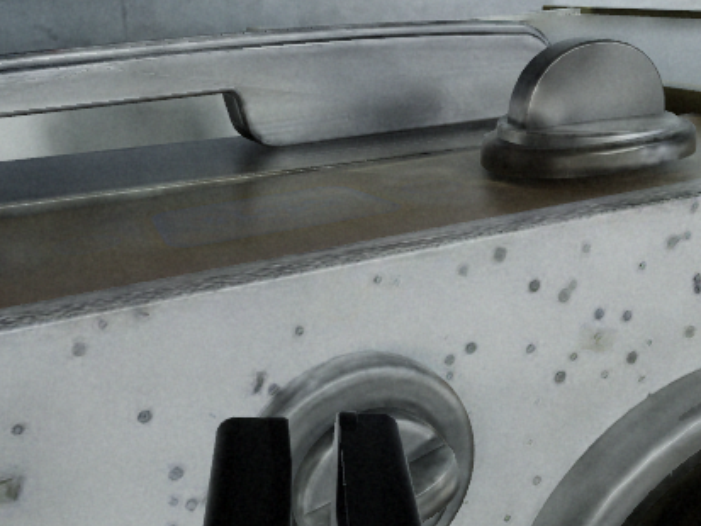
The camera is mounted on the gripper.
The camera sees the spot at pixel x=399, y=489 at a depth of 8.7 centimeters.
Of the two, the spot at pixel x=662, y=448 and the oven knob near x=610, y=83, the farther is the oven knob near x=610, y=83.
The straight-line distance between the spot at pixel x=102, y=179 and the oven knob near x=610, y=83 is 14.5 centimeters.
